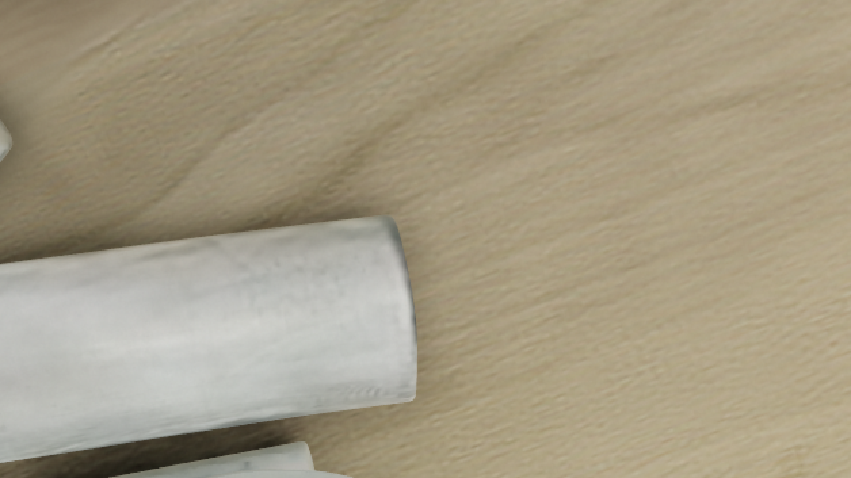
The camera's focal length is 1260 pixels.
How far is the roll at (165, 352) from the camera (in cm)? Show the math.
Real span ≈ 3.2 cm
Edge pixels: (150, 243), (177, 434)
Span in the image = √((177 - 150)² + (434 - 243)²) = 193 px
Distance from the camera = focal length · real span / span in the image = 1260 · 3.2 / 193 = 20.9 cm
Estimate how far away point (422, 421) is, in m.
0.235
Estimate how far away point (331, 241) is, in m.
0.203
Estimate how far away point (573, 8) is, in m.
0.216
